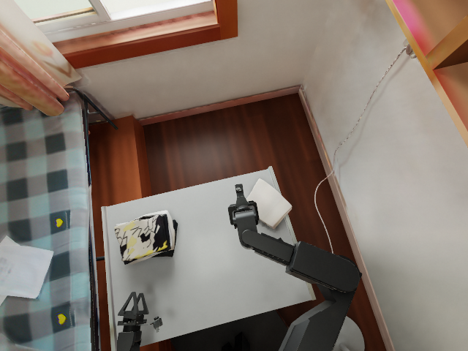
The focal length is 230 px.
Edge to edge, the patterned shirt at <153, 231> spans 18.8 centimeters.
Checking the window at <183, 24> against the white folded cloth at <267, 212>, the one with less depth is the white folded cloth.
